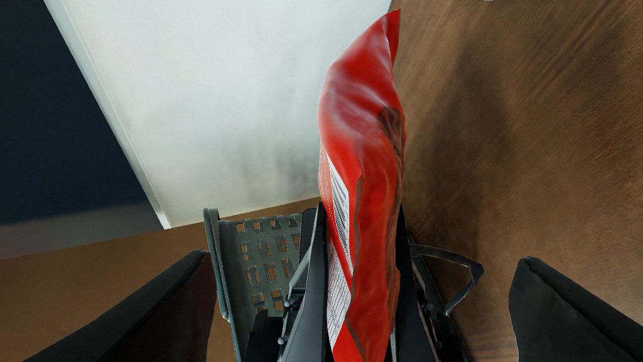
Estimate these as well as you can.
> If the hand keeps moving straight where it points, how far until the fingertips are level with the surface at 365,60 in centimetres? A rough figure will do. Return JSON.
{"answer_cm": 9}
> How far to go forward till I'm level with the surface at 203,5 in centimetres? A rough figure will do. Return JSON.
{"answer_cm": 42}
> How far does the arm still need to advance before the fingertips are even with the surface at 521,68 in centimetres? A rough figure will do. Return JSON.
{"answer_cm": 28}
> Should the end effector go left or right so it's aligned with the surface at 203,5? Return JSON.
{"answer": "left"}
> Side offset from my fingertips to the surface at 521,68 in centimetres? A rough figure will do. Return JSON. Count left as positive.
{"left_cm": -14}
